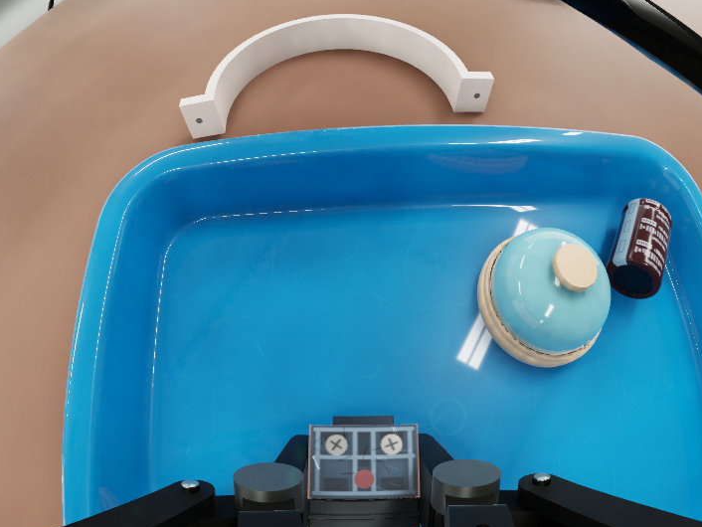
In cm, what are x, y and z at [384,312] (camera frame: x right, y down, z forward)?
(1.5, 2.2, 17.5)

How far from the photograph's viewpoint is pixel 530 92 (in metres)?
0.254

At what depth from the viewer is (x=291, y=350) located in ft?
0.548

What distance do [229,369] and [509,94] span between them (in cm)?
25.4

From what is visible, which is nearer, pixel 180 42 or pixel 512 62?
pixel 512 62

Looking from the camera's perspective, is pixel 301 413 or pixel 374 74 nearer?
pixel 301 413

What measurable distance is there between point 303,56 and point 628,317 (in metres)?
0.279

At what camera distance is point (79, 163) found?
0.228 metres

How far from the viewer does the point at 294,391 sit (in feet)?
0.521

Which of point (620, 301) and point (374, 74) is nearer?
point (620, 301)

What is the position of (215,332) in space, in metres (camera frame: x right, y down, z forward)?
(-0.062, 0.031, 0.170)

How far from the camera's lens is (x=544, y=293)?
144 millimetres

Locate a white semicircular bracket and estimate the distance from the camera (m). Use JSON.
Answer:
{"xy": [209, 111], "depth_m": 0.214}

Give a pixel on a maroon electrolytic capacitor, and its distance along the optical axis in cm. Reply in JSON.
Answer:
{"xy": [628, 275], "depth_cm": 16.3}

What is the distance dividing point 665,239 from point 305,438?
194 millimetres

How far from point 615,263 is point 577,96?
0.167m

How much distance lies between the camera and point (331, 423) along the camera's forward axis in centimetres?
15.3

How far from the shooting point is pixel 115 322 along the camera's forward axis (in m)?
0.145

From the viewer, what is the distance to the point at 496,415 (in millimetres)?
153
